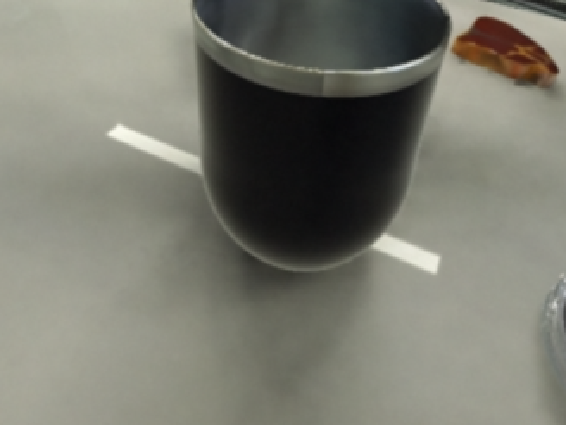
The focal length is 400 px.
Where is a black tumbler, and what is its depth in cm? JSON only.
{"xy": [314, 76], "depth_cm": 9.7}
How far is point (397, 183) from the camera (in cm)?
14.0
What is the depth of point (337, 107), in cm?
10.4
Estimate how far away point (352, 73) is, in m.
0.097
